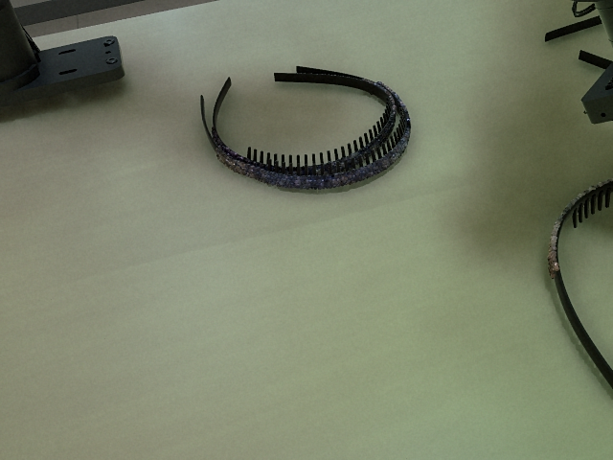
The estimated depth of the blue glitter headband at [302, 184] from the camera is 375 millimetres.
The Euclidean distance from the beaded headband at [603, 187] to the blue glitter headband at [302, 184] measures 178 millimetres.
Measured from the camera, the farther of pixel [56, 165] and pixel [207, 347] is pixel [56, 165].
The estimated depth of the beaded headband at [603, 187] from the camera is 325 millimetres.
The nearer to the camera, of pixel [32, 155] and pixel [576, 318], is pixel [576, 318].
